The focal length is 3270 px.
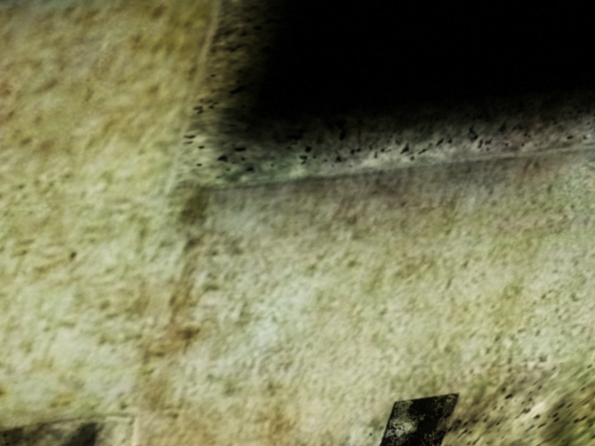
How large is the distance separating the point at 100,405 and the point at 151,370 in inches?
2.12

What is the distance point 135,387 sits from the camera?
9.322 feet

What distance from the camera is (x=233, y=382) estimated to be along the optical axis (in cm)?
289.3

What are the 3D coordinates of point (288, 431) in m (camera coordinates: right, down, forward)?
(-0.008, 0.189, 2.971)

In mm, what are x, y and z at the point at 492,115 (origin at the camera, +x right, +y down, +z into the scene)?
(167, -92, 2805)

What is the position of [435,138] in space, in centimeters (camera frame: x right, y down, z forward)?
(11.8, -7.2, 279.3)

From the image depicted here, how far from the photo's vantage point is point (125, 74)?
258.8cm

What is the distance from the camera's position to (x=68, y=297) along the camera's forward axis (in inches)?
107.47

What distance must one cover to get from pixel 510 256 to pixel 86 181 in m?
0.469

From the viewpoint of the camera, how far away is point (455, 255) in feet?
9.537

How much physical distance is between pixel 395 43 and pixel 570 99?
21.3 centimetres

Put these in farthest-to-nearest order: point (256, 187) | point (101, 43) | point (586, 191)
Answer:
point (586, 191) → point (256, 187) → point (101, 43)

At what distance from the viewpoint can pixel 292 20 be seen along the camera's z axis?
262.7cm

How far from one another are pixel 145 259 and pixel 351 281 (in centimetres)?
21.9

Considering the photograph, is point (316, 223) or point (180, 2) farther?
point (316, 223)

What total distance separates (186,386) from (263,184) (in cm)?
22.9

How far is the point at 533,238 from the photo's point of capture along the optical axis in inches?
115.67

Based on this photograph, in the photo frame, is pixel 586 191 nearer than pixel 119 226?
No

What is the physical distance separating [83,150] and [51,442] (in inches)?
13.18

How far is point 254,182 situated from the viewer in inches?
107.62

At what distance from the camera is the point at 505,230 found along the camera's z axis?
2.914 metres

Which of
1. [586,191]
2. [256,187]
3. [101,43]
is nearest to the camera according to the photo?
[101,43]

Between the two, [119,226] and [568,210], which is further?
[568,210]
